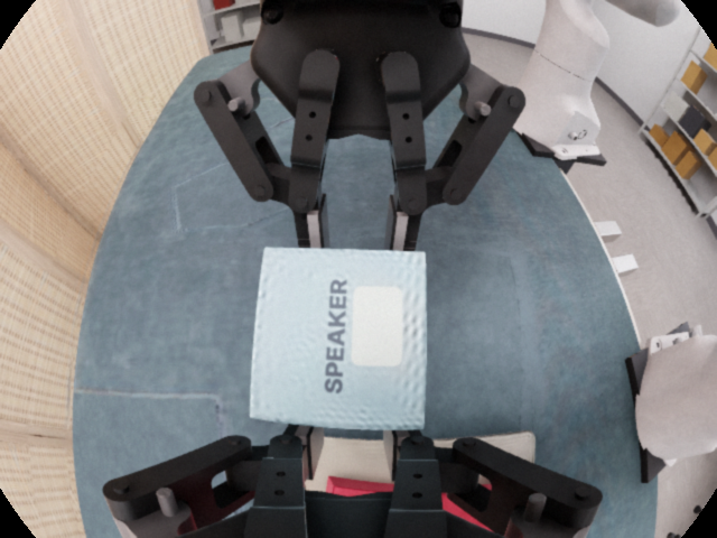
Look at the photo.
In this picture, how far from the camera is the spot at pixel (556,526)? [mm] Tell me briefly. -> Around 40mm.
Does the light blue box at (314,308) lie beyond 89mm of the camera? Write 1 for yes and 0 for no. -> 1
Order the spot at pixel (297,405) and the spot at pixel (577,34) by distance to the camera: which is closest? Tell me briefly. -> The spot at pixel (297,405) is closer to the camera.
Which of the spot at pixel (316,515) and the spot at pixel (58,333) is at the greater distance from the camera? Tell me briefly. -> The spot at pixel (58,333), by depth.
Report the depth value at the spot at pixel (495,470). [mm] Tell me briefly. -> Around 66mm.
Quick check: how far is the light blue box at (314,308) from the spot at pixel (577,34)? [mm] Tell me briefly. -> The distance is about 475mm.
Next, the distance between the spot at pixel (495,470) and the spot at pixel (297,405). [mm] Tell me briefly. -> Close to 73mm.
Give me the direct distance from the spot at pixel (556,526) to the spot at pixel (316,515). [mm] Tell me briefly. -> About 62mm.
